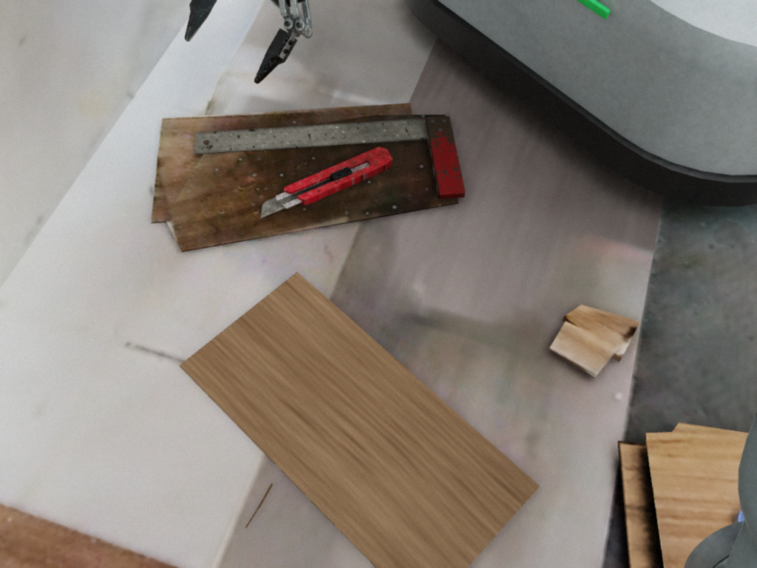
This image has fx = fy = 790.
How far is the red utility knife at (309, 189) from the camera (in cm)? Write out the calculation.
True span ≈ 16.1 cm
Endpoints: (261, 210), (391, 155)
Span in the image = √((391 − 261)² + (210 − 155)²) = 141 px
Depth = focal length × true span ÷ span in the image = 790 × 16.1 ÷ 141 = 90.2 cm
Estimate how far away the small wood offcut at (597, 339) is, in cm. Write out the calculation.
True span ≈ 6.4 cm
Endpoints: (564, 323), (623, 353)
Span in the image = √((623 − 564)² + (353 − 323)²) = 66 px
Depth = focal length × true span ÷ span in the image = 790 × 6.4 ÷ 66 = 76.6 cm
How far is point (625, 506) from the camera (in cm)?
70.0
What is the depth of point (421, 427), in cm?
74.4
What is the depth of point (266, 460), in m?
0.73
